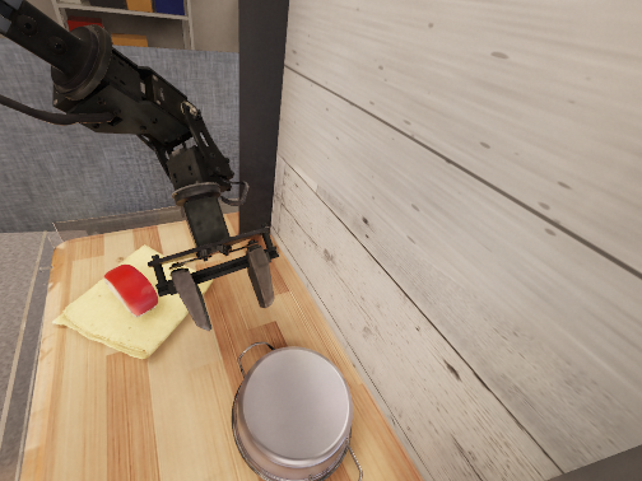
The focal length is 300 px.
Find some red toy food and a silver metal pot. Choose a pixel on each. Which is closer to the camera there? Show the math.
Red toy food: at (140, 303), depth ~ 27.4 cm
Silver metal pot: at (293, 410), depth ~ 21.8 cm
Depths: 21.8 < 27.4
Closer: silver metal pot
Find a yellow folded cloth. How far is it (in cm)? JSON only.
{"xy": [120, 328], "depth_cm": 27.1}
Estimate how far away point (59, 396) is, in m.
0.233
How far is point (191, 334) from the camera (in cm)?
28.7
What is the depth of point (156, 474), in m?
0.205
